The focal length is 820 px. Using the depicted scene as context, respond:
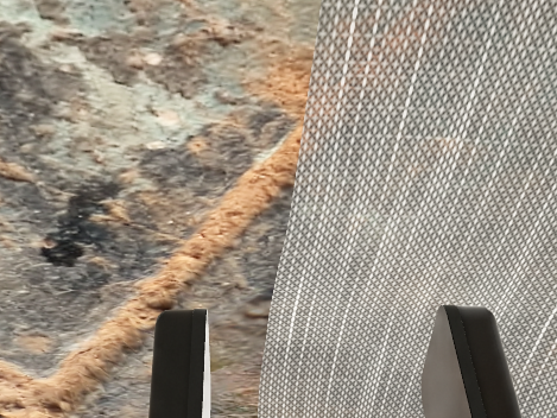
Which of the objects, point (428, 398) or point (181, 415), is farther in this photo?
point (428, 398)

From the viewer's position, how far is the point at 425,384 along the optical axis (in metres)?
0.125

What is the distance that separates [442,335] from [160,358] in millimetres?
39

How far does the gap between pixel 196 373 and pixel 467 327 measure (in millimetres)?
37

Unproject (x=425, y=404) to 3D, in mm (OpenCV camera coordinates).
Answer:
(22, 30, 126)

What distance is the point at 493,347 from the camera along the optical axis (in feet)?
0.357

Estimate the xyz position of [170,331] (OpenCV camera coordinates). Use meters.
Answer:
(-0.015, 0.017, 0.110)

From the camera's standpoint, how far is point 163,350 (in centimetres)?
10.8

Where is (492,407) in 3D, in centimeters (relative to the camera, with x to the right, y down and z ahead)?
(2.6, 2.4, 10.2)

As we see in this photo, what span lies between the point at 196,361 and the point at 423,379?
0.039 m

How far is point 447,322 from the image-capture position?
0.113 meters

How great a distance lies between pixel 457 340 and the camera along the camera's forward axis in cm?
10.9

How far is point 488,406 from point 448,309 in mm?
16

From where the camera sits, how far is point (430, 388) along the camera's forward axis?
12.2 centimetres

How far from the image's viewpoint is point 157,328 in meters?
0.111

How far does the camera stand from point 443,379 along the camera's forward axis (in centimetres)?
11.5

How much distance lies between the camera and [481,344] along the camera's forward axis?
0.109 metres

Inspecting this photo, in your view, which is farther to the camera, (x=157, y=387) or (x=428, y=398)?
(x=428, y=398)
